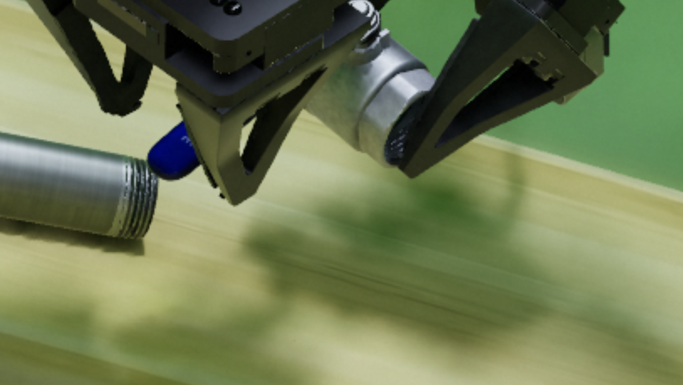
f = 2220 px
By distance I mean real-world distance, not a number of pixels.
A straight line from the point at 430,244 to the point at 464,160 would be 4.3 inches long.
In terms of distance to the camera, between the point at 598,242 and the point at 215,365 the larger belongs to the point at 598,242.
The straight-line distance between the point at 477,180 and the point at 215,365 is 10.6 inches.
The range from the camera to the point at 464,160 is 41.3 inches.
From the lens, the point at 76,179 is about 33.0 inches away.
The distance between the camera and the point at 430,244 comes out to 37.4 inches.
